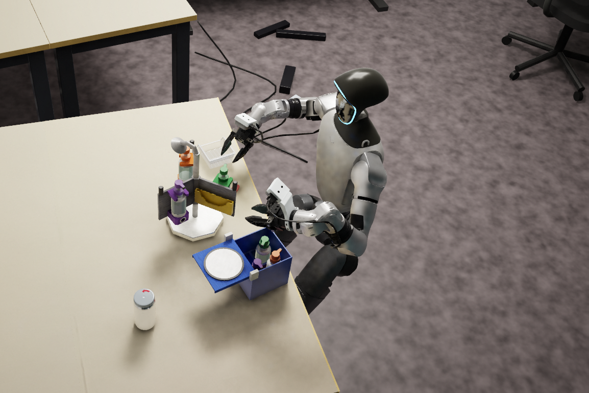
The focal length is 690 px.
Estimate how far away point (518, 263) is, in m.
3.021
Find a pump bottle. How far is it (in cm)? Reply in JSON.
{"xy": [181, 203], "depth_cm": 185.9}
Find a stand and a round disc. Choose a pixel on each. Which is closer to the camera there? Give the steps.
Stand: at (198, 207), depth ≈ 204.1 cm
Round disc: at (228, 258), depth ≈ 178.0 cm
Depths: 178.0 < 204.1
Answer: round disc
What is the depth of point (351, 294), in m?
2.832
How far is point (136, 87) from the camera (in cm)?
368.2
